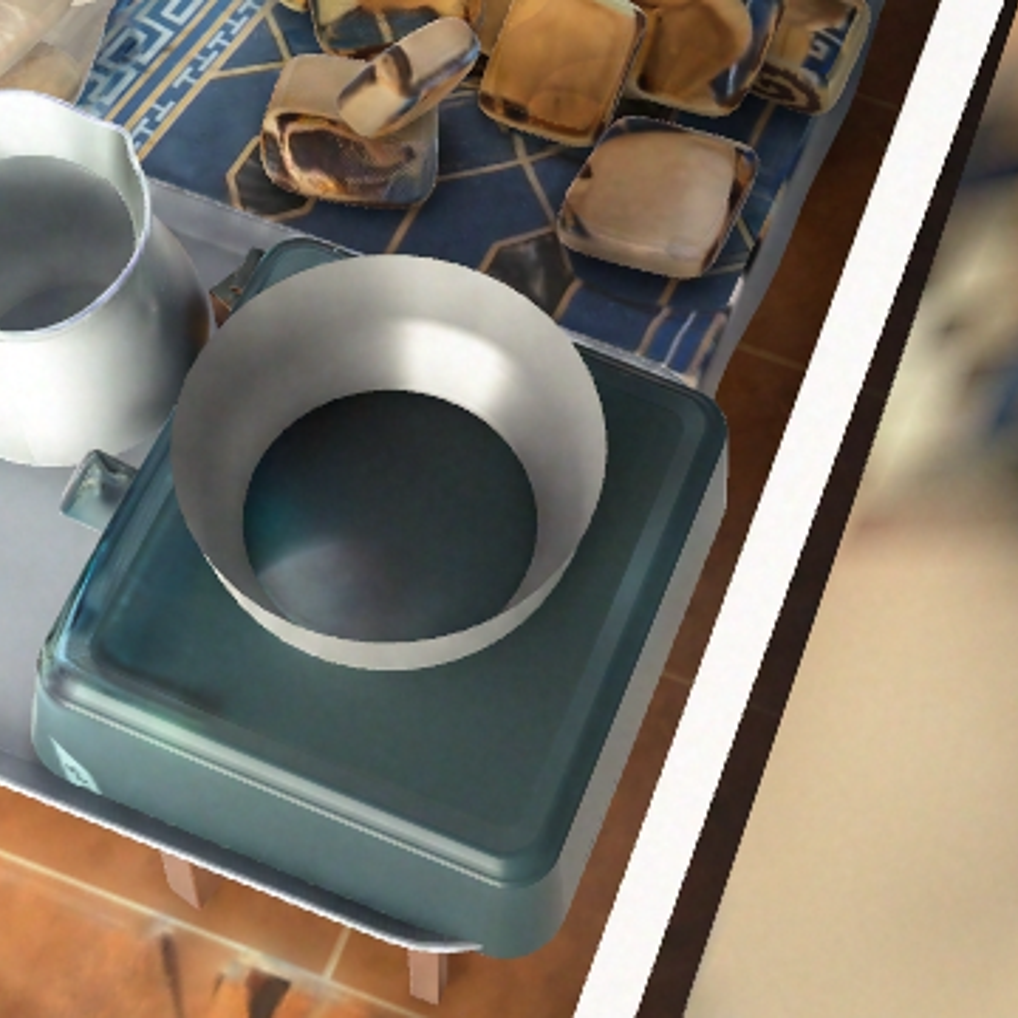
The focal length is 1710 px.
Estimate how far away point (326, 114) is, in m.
1.167
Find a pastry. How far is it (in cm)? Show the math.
Pixel: (680, 185)
Edge pixels: (579, 170), (734, 222)
Size in the image = √((734 - 579)² + (222 - 170)²) = 163 px
True size ≈ 11.2 cm
Depth = focal length × true size / size in the image = 1710 × 11.2 / 163 = 117.5 cm
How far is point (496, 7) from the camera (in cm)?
124.8
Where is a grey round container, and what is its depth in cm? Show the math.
Pixel: (343, 303)
Edge pixels: (241, 604), (538, 308)
Size in the image = √((538 - 241)² + (604 - 308)²) = 419 px
True size ≈ 21.1 cm
Depth = focal length × true size / size in the image = 1710 × 21.1 / 419 = 86.1 cm
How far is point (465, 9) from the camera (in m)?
1.219
